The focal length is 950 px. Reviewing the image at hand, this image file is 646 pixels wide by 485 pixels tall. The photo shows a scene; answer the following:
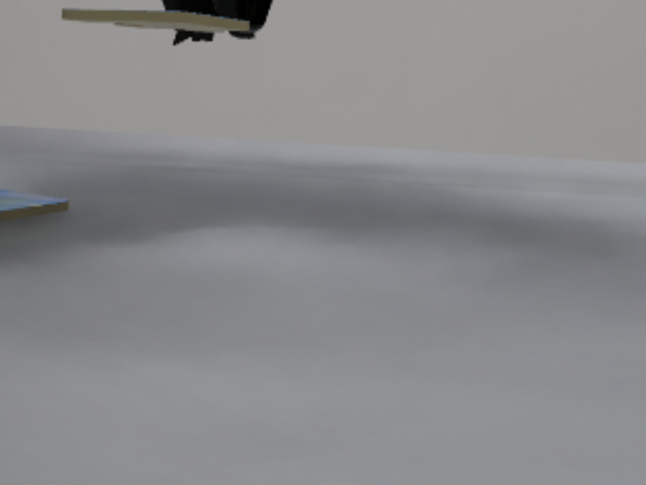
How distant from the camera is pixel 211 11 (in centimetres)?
23.3

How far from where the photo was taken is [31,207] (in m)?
0.206

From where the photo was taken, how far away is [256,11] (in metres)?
0.231

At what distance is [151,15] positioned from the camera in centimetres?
19.0

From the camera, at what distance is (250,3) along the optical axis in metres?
0.230
